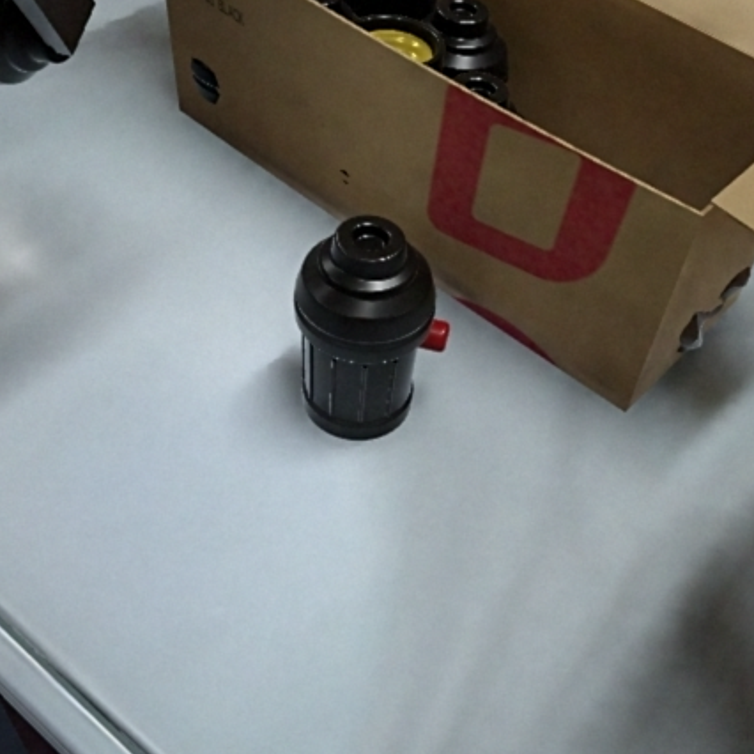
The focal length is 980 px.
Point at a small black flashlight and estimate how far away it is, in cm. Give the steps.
Position in the image: (353, 285)
Edges: (300, 334), (437, 320)
Apparent size = √((437 - 300)² + (334 - 320)²) = 138 px
Actual size ≈ 3.9 cm
Distance from the camera = focal length · actual size / apparent size = 980 · 3.9 / 138 = 27.7 cm
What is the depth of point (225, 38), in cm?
34.3
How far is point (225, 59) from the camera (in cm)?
35.1
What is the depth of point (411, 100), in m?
0.30
